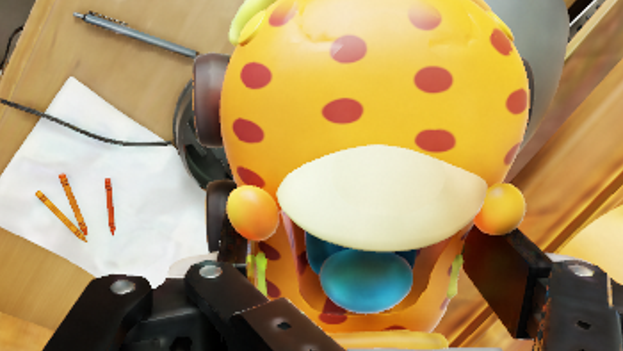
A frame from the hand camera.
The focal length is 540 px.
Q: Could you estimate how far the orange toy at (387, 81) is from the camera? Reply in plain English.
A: About 12.9 centimetres from the camera.
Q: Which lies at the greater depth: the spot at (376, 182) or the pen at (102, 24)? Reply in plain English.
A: Farther: the pen at (102, 24)
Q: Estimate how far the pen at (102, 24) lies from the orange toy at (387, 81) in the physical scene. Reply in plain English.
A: Best guess: 50.7 centimetres.
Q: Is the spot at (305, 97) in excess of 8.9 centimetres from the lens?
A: yep
